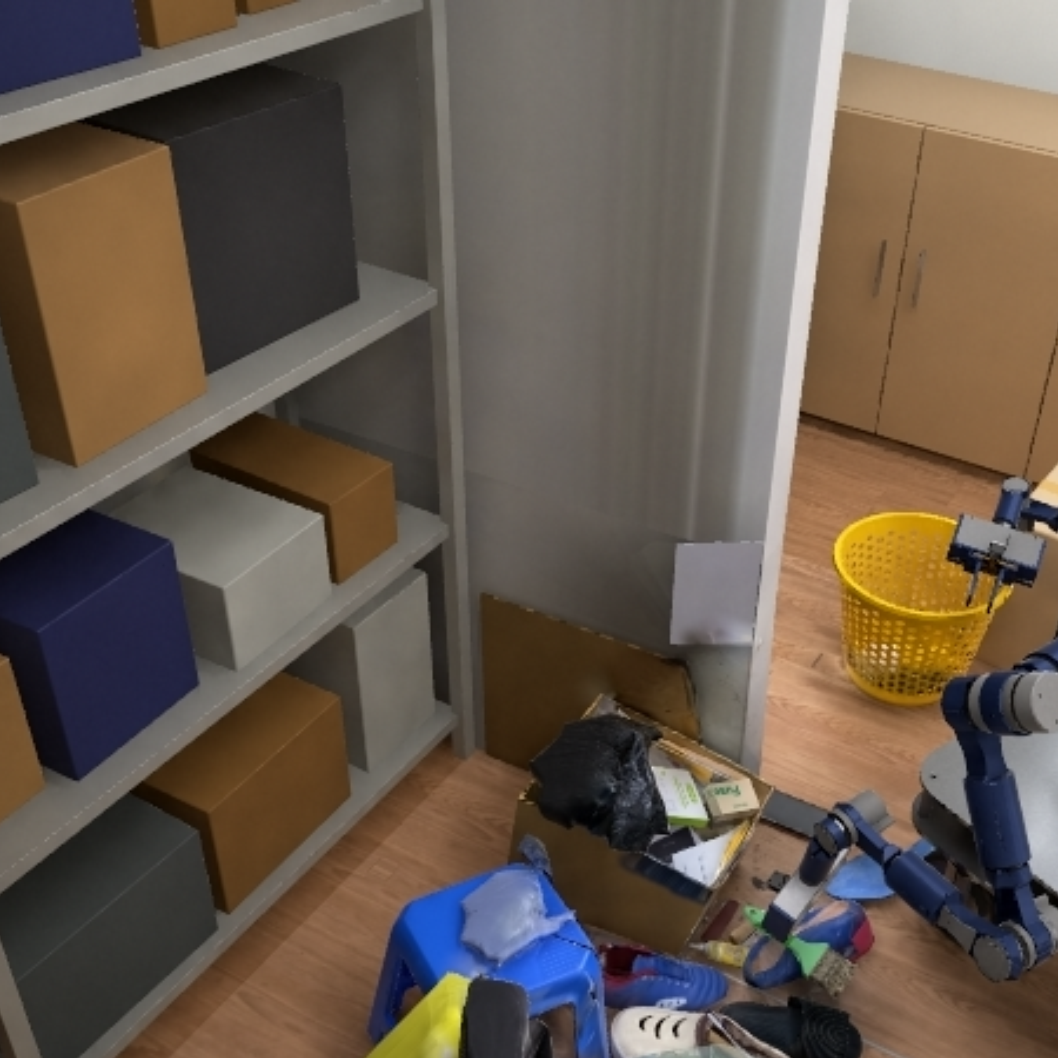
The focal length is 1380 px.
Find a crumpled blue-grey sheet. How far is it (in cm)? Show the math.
Location: (490, 911)
Edge pixels: (469, 947), (540, 892)
Size in the image = √((540 − 469)² + (947 − 892)²) = 90 px
Actual size ≈ 12.2 cm
Distance from the camera = focal length × actual size / size in the image = 1380 × 12.2 / 90 = 187.1 cm
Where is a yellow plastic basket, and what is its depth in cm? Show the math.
Location: (918, 638)
Edge pixels: (858, 683), (950, 519)
Size in the image = √((950 − 858)² + (683 − 519)²) = 188 px
Actual size ≈ 39.2 cm
Distance from the camera = focal length × actual size / size in the image = 1380 × 39.2 / 188 = 287.7 cm
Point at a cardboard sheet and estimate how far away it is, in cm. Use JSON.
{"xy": [560, 673], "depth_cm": 239.6}
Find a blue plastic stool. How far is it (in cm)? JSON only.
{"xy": [417, 939], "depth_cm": 190.8}
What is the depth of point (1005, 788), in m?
1.738
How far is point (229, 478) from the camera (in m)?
2.131
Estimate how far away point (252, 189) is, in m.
1.741
